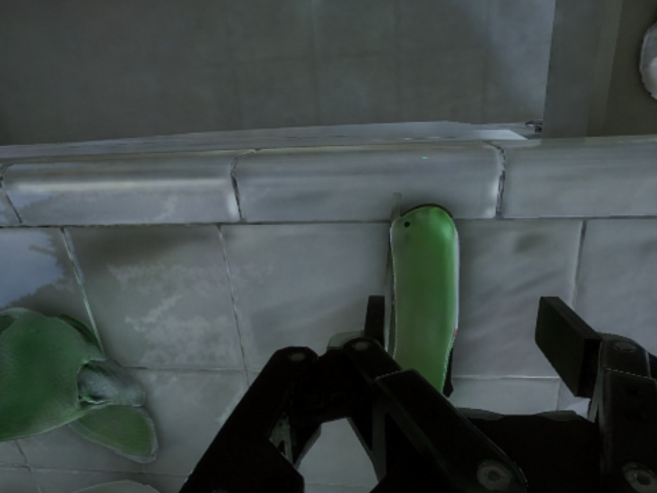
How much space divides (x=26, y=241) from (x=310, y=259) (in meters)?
0.200

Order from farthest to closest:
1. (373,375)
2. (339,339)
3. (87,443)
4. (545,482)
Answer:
(87,443) > (339,339) > (373,375) > (545,482)

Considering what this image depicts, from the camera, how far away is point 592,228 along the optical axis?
8.27 inches

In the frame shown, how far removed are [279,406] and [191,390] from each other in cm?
24.5

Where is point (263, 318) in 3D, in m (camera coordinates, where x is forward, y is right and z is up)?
(0.274, -0.044, -0.051)

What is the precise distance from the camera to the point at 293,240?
251mm

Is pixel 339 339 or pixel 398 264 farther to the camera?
pixel 398 264

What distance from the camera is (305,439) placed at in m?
0.112

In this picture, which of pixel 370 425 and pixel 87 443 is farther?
pixel 87 443

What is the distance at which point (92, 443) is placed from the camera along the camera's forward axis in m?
0.348

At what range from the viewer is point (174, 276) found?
0.909 ft

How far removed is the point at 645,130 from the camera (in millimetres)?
342

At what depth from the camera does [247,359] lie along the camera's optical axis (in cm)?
28.8

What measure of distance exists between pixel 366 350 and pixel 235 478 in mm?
51

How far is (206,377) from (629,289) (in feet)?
0.970

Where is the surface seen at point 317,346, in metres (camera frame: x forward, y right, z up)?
(0.272, -0.007, -0.071)

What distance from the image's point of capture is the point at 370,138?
338 mm
